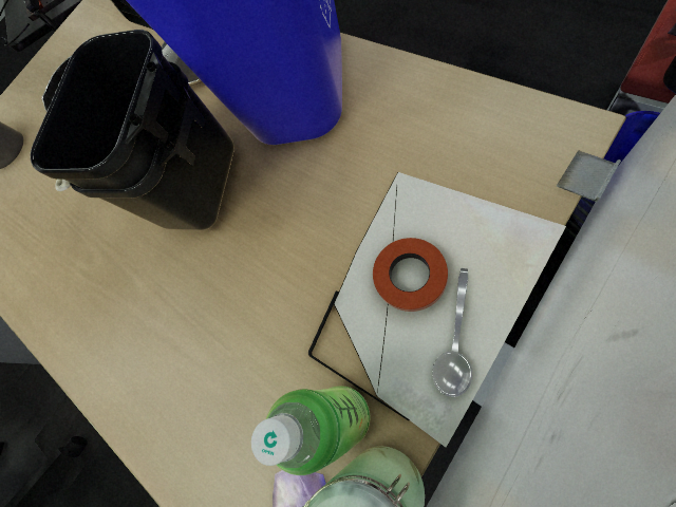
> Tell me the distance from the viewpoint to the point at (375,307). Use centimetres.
47.3
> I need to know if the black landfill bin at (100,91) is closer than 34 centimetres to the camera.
No
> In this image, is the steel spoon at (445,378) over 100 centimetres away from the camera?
No
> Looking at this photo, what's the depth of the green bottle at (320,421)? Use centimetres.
28.9
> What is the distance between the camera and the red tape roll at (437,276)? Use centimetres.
44.7
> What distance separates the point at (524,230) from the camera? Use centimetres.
45.5
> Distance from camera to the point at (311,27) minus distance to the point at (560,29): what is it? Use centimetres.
-96.0
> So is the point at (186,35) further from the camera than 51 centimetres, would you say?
No
